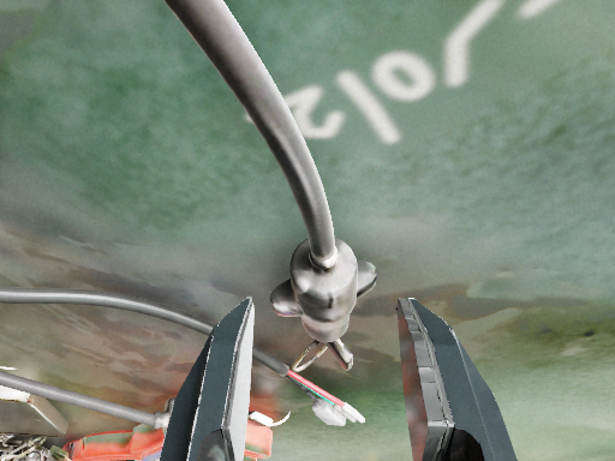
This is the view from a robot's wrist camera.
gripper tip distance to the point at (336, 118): 58 mm
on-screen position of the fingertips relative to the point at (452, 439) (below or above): above
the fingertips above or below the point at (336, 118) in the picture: below
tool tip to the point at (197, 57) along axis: 15 mm
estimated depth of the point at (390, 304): 210 mm
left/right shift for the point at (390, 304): right by 31 mm
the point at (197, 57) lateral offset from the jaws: left by 35 mm
